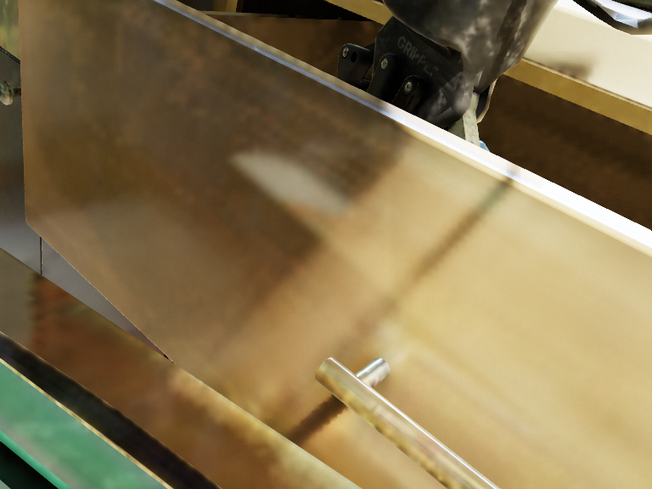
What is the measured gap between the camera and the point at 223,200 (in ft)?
0.928

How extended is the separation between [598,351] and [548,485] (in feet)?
0.202

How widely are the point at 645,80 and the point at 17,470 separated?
32.8cm

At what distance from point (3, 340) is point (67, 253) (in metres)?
0.224

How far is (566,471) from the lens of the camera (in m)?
0.204

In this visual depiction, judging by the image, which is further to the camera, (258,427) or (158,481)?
(258,427)

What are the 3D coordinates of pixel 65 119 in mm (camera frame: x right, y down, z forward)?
(-168, -81, 358)

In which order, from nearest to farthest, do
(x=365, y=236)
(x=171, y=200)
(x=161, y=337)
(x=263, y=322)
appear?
(x=365, y=236) < (x=263, y=322) < (x=171, y=200) < (x=161, y=337)

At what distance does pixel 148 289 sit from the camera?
35.2cm

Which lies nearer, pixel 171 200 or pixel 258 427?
pixel 258 427

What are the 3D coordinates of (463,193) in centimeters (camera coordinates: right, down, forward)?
(4.9, -1.8, 19.9)

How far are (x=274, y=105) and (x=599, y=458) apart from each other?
0.187m

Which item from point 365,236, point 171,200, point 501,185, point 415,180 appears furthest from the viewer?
point 171,200

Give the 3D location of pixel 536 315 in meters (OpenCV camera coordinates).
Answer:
(0.074, 0.025, 0.194)

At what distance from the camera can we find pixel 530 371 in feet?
0.663

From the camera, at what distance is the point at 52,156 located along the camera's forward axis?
1.258ft

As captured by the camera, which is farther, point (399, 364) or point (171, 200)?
point (171, 200)

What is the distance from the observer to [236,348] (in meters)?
0.311

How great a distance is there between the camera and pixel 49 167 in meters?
0.390

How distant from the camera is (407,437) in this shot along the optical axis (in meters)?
0.212

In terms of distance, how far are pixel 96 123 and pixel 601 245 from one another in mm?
288

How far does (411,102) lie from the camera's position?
267mm

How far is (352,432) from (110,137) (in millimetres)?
219
